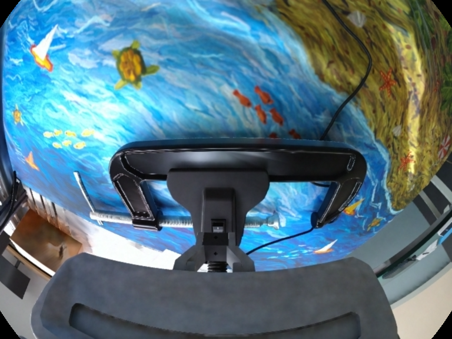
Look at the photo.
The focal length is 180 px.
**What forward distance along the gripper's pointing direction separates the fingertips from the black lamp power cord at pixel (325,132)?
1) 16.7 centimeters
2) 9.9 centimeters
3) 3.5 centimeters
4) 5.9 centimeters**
4

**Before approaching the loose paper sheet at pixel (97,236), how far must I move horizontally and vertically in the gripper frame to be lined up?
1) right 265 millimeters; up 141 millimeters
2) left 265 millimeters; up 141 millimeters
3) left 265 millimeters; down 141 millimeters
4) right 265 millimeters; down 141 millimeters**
3

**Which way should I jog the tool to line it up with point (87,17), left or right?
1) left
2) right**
1

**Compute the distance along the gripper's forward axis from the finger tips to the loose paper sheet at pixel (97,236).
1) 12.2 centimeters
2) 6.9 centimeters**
1

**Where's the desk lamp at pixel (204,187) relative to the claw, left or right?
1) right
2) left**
2

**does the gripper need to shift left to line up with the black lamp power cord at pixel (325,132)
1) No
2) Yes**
1

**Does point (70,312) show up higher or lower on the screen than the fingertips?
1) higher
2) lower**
2

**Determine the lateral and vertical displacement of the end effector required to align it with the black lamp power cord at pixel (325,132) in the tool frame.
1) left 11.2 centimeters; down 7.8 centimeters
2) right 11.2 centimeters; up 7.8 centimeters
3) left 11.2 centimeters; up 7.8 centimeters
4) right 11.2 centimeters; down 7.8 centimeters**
2

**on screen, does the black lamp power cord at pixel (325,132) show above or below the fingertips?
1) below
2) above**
2

